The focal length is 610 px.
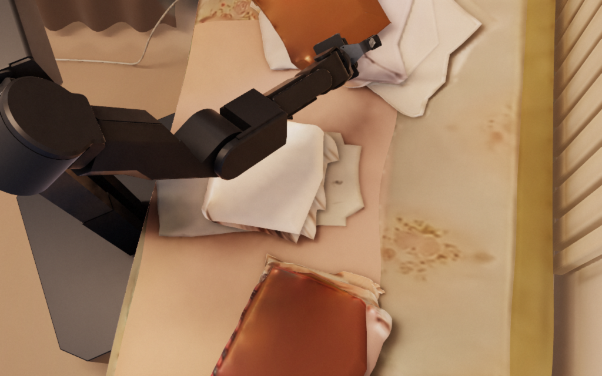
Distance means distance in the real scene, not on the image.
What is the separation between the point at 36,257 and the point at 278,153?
2.804 ft

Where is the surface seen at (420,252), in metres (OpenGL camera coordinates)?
(0.267, -0.146, -1.361)

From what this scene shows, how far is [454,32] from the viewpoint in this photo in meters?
1.500

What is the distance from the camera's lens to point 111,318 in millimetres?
1689

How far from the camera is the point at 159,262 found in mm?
1389

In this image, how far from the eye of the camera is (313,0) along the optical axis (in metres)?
1.463

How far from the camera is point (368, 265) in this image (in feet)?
4.453

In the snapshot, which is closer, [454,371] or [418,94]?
[454,371]

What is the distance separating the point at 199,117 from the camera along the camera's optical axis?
3.509 feet

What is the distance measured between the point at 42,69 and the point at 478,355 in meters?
1.007

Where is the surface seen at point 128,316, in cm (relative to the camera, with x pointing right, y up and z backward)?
(-38.6, -28.9, -135.7)

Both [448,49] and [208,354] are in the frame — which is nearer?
[208,354]

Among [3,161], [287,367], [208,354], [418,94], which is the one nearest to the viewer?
[3,161]

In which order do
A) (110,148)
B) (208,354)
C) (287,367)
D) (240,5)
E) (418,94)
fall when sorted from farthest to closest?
(240,5) > (418,94) > (208,354) > (287,367) > (110,148)

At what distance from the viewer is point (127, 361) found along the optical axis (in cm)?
132.4

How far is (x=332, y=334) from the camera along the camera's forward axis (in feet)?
4.069

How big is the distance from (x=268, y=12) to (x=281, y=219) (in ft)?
1.719

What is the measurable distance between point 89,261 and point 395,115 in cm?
96.4

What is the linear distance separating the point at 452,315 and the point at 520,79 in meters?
0.607

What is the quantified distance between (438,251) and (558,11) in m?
0.788

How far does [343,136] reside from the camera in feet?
4.797

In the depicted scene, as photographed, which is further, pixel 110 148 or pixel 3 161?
pixel 110 148

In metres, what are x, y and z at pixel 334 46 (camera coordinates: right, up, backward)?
(0.070, 0.293, -1.256)
